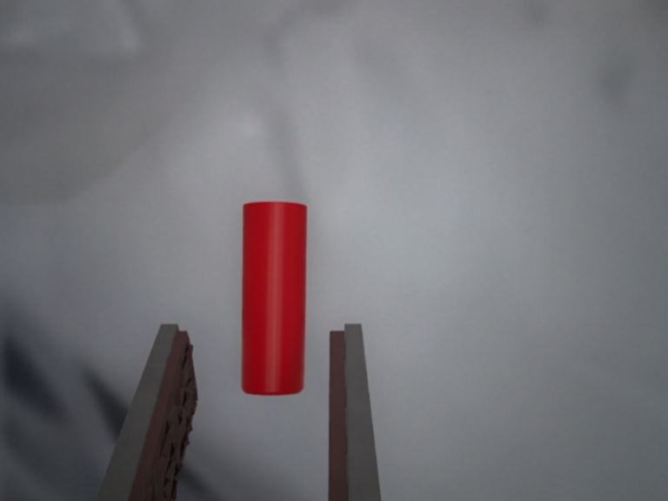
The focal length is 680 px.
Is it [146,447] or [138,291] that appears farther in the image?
[138,291]

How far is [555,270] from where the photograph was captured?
0.554 feet

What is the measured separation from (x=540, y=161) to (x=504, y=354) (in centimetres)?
4.9

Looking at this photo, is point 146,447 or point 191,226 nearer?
point 146,447

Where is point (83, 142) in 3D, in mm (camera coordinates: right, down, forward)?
(-63, -27, 170)

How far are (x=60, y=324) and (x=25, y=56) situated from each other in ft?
0.225

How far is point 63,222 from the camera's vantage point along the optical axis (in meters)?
0.169

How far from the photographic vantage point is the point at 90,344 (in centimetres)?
16.7

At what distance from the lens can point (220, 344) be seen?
0.167m

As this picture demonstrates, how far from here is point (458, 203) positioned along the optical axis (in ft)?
0.557

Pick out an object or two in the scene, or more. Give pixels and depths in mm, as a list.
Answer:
- red cylinder (263, 345): 153 mm

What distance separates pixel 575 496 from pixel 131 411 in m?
0.109

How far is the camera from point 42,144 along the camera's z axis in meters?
0.170

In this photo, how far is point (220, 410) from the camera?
0.166 metres

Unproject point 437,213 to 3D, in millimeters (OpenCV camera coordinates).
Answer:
(26, -9, 170)

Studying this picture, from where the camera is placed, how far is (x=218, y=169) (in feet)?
0.559

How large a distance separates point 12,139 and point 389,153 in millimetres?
95
